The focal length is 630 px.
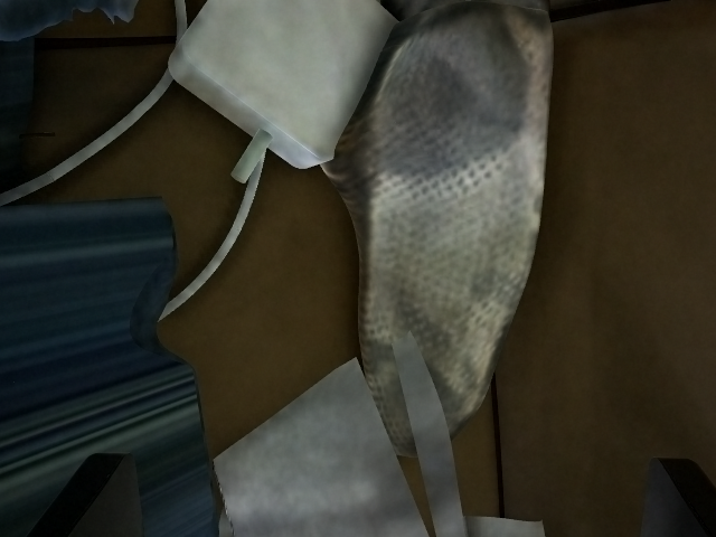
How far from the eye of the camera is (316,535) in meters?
0.238

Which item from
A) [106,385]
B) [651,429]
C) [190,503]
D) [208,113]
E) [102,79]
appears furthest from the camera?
[208,113]

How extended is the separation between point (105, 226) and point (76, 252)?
1.2cm

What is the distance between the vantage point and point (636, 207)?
22.3 centimetres

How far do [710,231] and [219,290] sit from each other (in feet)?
0.646

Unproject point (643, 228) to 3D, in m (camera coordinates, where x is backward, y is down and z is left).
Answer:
(-0.221, -0.014, -0.102)

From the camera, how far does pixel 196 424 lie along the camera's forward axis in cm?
20.8

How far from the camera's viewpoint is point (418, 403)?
9.40 inches

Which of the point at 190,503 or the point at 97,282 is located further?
the point at 190,503

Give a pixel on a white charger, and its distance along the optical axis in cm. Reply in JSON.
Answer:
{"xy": [270, 58], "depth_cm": 24.0}

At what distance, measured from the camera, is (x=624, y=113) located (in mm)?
224

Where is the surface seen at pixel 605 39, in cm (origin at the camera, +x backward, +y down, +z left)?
(-23.1, -8.6, -9.3)

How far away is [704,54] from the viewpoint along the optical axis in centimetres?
19.3

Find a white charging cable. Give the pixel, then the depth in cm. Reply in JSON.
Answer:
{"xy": [57, 171], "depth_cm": 23.9}

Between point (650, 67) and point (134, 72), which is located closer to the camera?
point (650, 67)

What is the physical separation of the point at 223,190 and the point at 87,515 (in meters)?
0.204

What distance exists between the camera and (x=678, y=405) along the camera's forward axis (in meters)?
0.218

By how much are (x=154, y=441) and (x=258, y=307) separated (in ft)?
0.349

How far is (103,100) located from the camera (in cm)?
25.8
